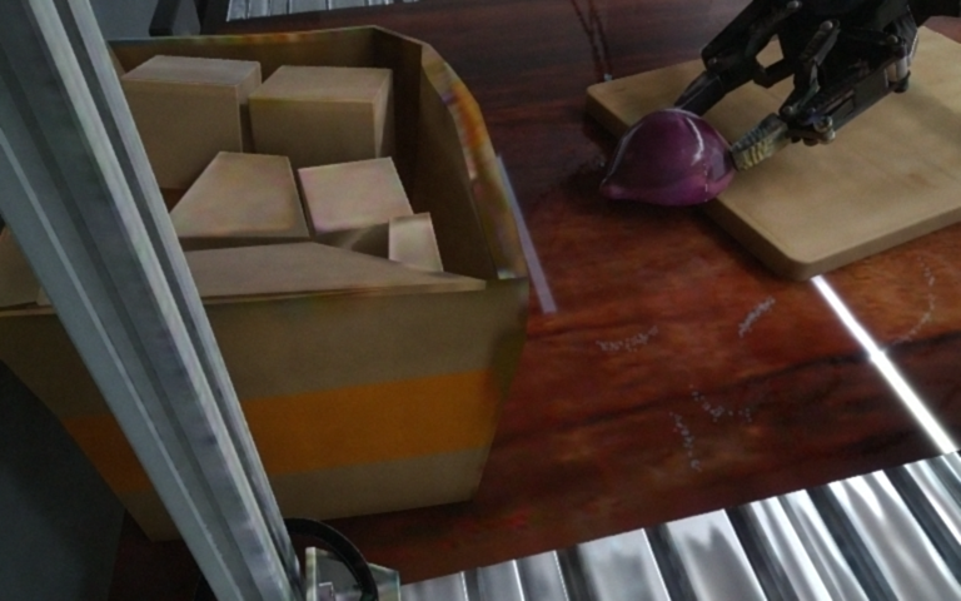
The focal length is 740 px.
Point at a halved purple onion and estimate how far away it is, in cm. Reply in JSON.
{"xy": [661, 163], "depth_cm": 45.7}
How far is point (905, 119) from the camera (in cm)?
54.1
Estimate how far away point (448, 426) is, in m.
0.291
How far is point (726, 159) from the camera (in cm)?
46.8
